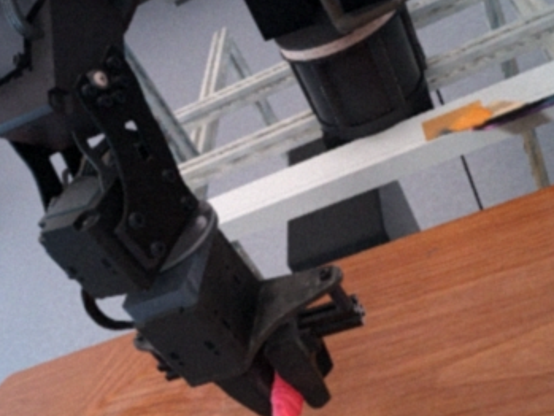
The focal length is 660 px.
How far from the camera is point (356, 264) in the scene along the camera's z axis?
412 mm

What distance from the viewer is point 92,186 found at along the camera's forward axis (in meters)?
0.221

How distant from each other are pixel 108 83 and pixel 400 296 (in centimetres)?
22.0

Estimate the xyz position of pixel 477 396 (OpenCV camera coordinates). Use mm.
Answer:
(94, 88, 302)

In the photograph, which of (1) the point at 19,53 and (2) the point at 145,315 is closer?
(1) the point at 19,53

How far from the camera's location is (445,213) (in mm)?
1385

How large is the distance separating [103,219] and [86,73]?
0.046 meters

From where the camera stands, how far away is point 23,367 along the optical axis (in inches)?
66.70

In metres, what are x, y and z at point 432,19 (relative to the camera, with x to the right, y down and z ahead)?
(0.147, -0.178, 0.633)

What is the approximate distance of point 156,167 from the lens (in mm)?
226

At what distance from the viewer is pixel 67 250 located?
0.715 ft

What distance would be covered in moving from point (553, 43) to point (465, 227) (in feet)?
0.699

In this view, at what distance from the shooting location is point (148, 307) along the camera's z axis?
23.2 cm

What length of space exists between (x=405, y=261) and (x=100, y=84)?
238mm

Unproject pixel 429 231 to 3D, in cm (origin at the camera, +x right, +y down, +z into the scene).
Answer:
(9.4, 1.4, 40.4)

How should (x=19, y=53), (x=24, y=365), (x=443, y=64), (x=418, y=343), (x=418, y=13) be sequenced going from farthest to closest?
(x=24, y=365), (x=418, y=13), (x=443, y=64), (x=418, y=343), (x=19, y=53)

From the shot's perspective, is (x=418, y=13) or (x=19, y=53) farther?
(x=418, y=13)

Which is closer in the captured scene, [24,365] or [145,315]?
[145,315]

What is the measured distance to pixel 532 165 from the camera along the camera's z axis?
1016 millimetres

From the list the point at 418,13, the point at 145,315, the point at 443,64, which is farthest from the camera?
the point at 418,13

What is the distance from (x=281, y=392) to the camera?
286mm

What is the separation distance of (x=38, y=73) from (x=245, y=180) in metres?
1.686

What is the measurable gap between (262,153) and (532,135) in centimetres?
55.9
